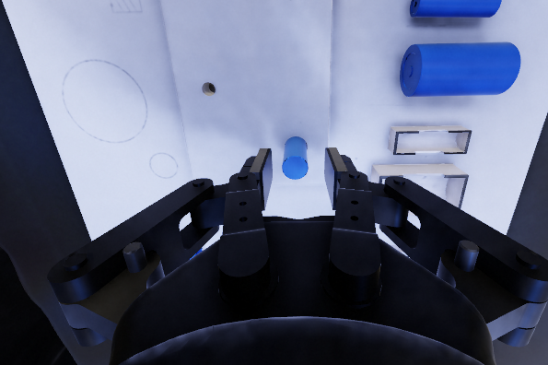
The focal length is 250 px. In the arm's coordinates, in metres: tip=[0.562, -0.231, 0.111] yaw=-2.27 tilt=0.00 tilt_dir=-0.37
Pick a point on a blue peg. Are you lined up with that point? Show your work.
Blue peg: pixel (297, 147)
Spot straight below the gripper: (298, 141)
Gap right in the picture ≈ -0.001 m
Gap up in the picture ≈ 0.007 m (measured in the arm's xy plane; from this camera angle, the point appears below the landing spot)
Picture right, in the arm's axes = (cos(yaw), sin(yaw)) = (cos(-2.27), sin(-2.27)) = (-0.644, -0.765)
Picture up, in the arm's axes = (-sin(yaw), cos(yaw)) = (0.765, -0.644)
Move = gap right × picture right + gap up × picture up = -0.001 × (-0.644, -0.765) + 0.007 × (0.765, -0.644) = (0.006, -0.004) m
Target = tip + move = (0.562, -0.231) + (0.006, -0.004) = (0.568, -0.235) m
Distance to move = √(0.006² + (-0.004)²) = 0.007 m
Lined up (within 0.02 m)? 0.007 < 0.02, so yes
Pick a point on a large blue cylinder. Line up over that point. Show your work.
Large blue cylinder: pixel (476, 66)
Spot straight below the gripper: (298, 141)
Gap right in the picture ≈ 0.105 m
Gap up in the picture ≈ 0.056 m
Picture right, in the arm's axes = (cos(yaw), sin(yaw)) = (cos(-2.27), sin(-2.27)) = (-0.644, -0.765)
Picture up, in the arm's axes = (-sin(yaw), cos(yaw)) = (0.765, -0.644)
Move = gap right × picture right + gap up × picture up = 0.105 × (-0.644, -0.765) + 0.056 × (0.765, -0.644) = (-0.025, -0.116) m
Target = tip + move = (0.562, -0.231) + (-0.025, -0.116) = (0.537, -0.347) m
Distance to move = √((-0.025)² + (-0.116)²) = 0.119 m
Lined up before moving (within 0.02 m)? 0.119 ≥ 0.02, so no
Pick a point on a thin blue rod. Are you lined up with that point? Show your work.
Thin blue rod: pixel (424, 3)
Spot straight below the gripper: (298, 141)
Gap right in the picture ≈ 0.077 m
Gap up in the picture ≈ 0.091 m
Picture right, in the arm's axes = (cos(yaw), sin(yaw)) = (cos(-2.27), sin(-2.27)) = (-0.644, -0.765)
Picture up, in the arm's axes = (-sin(yaw), cos(yaw)) = (0.765, -0.644)
Move = gap right × picture right + gap up × picture up = 0.077 × (-0.644, -0.765) + 0.091 × (0.765, -0.644) = (0.020, -0.118) m
Target = tip + move = (0.562, -0.231) + (0.020, -0.118) = (0.582, -0.349) m
Distance to move = √(0.020² + (-0.118)²) = 0.120 m
Lined up (within 0.02 m)? 0.120 ≥ 0.02, so no
